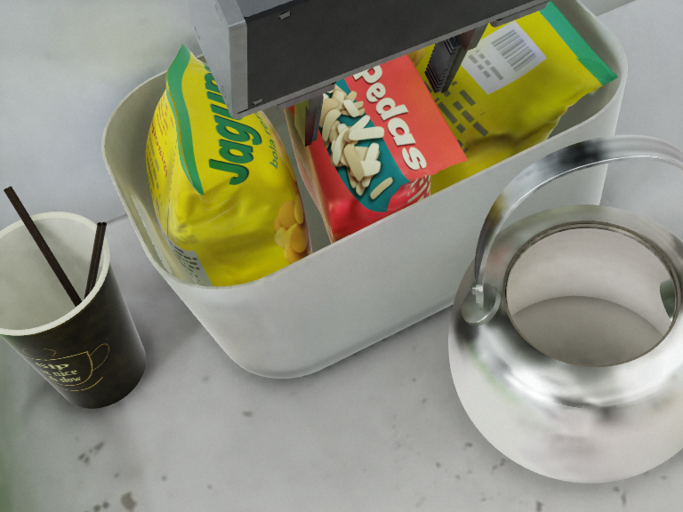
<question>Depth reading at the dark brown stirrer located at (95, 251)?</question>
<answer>0.527m.</answer>
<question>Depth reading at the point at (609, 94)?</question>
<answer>0.568m.</answer>
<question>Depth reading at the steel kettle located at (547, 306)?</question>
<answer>0.569m.</answer>
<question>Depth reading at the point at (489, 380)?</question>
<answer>0.472m.</answer>
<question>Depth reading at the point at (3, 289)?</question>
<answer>0.558m.</answer>
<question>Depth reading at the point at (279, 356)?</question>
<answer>0.553m.</answer>
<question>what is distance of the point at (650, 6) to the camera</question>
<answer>0.700m.</answer>
